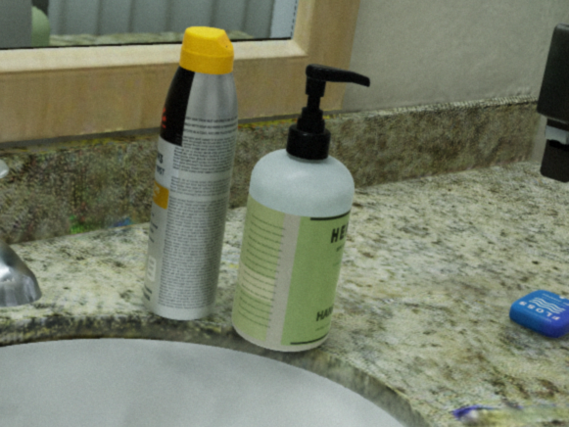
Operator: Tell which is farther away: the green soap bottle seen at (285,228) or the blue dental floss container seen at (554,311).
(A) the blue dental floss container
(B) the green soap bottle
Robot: (A)
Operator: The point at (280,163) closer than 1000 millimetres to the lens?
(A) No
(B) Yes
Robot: (B)
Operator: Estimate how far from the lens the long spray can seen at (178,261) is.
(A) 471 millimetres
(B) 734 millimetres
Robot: (B)
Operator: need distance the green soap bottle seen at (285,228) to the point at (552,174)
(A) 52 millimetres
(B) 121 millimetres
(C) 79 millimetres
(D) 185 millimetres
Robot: (D)
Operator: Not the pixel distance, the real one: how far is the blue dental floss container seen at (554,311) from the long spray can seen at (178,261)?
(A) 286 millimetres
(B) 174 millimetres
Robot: (A)
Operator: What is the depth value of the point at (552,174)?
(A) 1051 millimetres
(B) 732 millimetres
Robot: (B)
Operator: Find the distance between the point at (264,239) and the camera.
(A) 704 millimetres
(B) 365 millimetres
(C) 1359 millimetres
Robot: (A)
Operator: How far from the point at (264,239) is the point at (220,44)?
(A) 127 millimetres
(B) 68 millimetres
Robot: (A)
